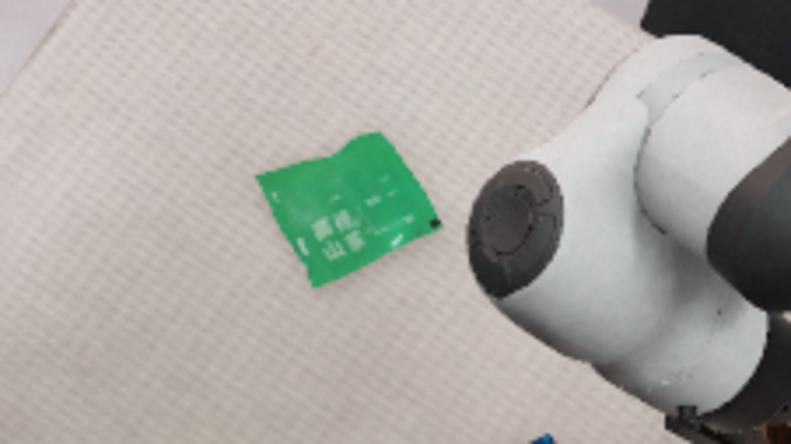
Determine whether the green packet is narrower than 0.06m.
No.
Need depth of the green packet from the camera. Use m.
2.07m.
